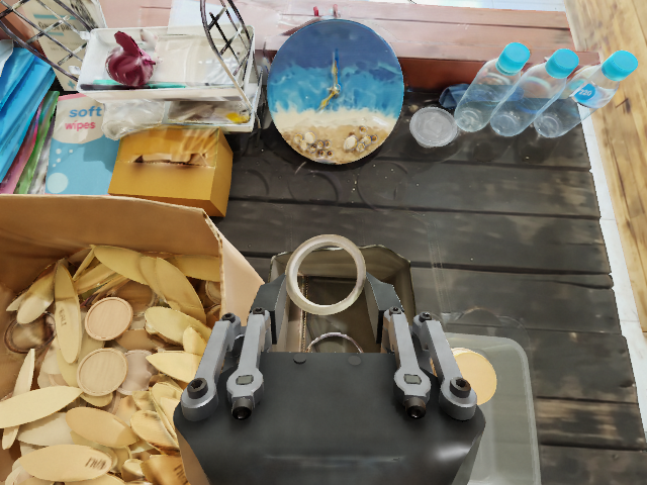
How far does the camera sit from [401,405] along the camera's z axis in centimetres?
8.9

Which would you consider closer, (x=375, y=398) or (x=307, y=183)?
(x=375, y=398)

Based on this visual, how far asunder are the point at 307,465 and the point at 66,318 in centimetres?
39.2

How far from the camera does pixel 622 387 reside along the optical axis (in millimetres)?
361

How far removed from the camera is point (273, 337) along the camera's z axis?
0.475ft

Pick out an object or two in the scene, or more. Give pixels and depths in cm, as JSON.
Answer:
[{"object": "blue beach clock", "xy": [335, 100], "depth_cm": 42.4}, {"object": "tape roll", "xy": [298, 298], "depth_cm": 18.3}, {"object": "water bottle", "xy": [554, 73], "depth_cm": 35.9}]

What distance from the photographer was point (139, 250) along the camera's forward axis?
0.333 m

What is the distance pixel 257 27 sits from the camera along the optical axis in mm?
506

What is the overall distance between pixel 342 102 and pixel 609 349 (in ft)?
1.601

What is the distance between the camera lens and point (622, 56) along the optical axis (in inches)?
13.91

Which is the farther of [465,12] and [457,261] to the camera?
[465,12]

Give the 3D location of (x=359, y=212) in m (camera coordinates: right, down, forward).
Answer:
(0.053, -0.044, 0.428)

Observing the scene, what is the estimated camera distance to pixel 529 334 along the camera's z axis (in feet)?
1.243

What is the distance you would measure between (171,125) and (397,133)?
341mm

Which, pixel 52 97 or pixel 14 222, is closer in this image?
pixel 14 222

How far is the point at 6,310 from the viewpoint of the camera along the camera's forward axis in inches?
11.98

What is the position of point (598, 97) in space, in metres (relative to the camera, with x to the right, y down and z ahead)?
(0.357, -0.188, 0.374)

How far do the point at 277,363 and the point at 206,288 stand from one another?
25.3 centimetres
